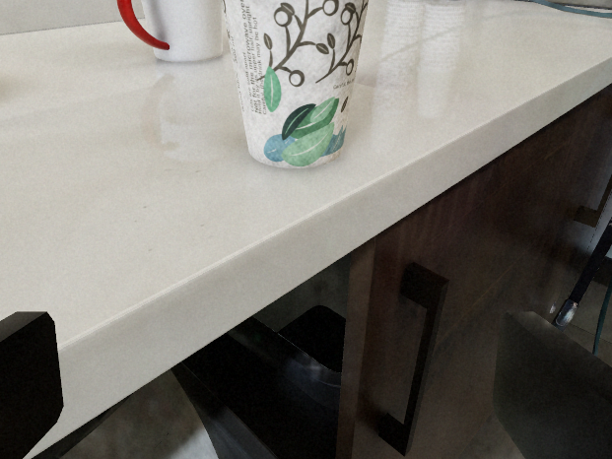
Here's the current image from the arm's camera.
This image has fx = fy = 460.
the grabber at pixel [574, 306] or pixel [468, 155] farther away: grabber at pixel [574, 306]
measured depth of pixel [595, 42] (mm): 587
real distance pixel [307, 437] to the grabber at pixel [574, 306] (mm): 668
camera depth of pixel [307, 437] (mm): 668
